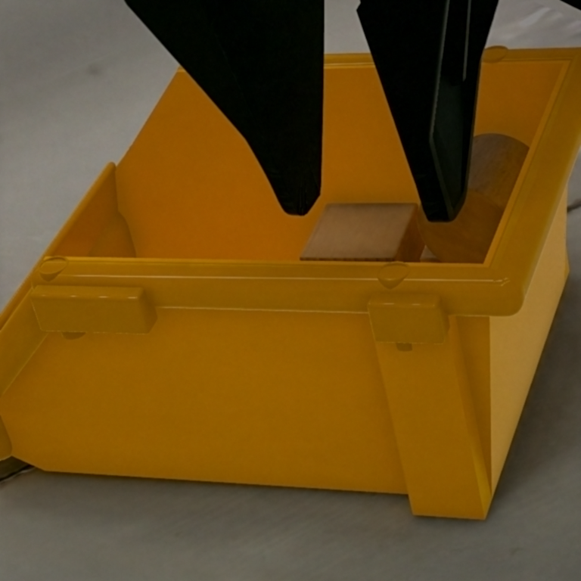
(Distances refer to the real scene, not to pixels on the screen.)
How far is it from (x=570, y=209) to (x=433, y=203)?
0.546 feet

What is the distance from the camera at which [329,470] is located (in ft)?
1.687

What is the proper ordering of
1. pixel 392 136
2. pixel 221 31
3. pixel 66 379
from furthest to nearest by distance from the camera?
pixel 392 136, pixel 66 379, pixel 221 31

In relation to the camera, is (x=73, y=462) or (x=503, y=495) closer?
(x=503, y=495)

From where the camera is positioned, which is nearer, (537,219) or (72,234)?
(537,219)

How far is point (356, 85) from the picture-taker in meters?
0.556

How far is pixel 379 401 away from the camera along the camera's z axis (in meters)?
0.492

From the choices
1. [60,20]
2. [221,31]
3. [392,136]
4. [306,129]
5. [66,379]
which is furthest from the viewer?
[60,20]

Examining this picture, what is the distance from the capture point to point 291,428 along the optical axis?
0.509 meters

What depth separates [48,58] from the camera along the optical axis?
0.793 metres

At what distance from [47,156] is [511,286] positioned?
0.313m

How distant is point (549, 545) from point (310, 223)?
0.151m

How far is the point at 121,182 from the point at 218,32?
163 millimetres

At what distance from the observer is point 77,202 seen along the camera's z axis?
683 mm

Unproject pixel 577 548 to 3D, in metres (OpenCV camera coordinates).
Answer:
(0.074, 0.066, 0.480)

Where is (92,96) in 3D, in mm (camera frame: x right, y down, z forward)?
(-80, -78, 754)

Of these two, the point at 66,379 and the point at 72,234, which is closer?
the point at 66,379

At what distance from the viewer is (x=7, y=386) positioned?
1.708ft

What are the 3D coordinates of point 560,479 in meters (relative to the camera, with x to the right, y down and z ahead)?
(0.073, 0.051, 0.504)

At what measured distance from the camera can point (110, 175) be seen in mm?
601

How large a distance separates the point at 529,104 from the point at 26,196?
22.9cm

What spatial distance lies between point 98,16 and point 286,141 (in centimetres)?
36.1

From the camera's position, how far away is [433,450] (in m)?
0.486
